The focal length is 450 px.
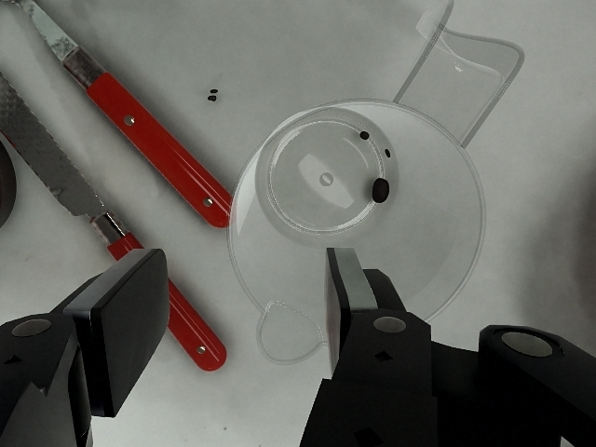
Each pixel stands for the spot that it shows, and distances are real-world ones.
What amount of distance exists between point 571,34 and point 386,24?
8.8cm

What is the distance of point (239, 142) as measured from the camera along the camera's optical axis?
21.7cm

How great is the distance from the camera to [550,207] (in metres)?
0.236

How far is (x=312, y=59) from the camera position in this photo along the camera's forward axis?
208 mm

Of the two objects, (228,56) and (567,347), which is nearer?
(567,347)

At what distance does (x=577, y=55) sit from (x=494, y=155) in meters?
0.058

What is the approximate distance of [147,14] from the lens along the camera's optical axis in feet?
0.650

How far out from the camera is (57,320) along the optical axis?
0.073m

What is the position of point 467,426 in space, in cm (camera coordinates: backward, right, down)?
(-6.3, 2.3, 2.8)

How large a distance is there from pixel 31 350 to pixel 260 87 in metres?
0.168

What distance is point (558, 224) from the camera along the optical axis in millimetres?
240

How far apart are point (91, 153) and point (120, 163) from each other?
14 mm

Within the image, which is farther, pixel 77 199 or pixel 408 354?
pixel 77 199

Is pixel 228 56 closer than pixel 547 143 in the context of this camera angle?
Yes

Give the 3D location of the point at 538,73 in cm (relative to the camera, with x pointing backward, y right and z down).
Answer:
(-21.6, 11.4, -7.1)

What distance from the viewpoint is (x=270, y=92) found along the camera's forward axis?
21.1cm

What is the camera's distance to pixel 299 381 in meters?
0.259
